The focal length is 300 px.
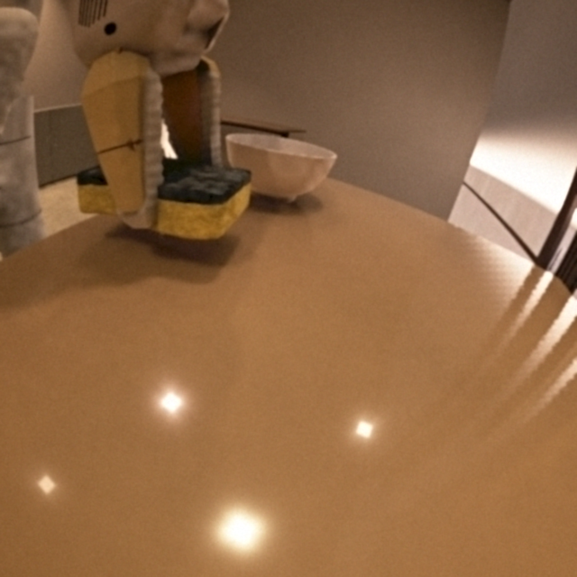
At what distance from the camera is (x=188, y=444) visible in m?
0.093

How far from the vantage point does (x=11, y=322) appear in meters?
0.109

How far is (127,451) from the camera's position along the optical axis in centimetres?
8.3

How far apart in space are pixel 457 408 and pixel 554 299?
31.1 centimetres

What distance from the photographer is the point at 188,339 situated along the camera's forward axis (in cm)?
13.4

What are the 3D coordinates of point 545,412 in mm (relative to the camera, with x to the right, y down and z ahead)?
(164, 79, 127)

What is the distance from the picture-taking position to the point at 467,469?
0.319 ft

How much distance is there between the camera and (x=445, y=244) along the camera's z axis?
0.324 m

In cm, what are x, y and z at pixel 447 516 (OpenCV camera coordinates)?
(6.2, 8.8, 7.9)

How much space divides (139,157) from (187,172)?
4.6 cm

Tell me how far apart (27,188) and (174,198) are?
0.736m

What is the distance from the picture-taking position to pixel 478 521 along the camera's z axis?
0.076 metres

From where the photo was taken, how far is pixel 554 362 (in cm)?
17.0

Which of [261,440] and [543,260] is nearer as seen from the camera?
[261,440]

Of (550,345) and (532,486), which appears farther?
(550,345)

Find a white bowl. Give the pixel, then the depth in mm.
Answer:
(298,161), 258 mm

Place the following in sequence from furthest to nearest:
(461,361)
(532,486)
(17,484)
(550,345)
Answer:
(550,345)
(461,361)
(532,486)
(17,484)

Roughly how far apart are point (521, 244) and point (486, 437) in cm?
152.8
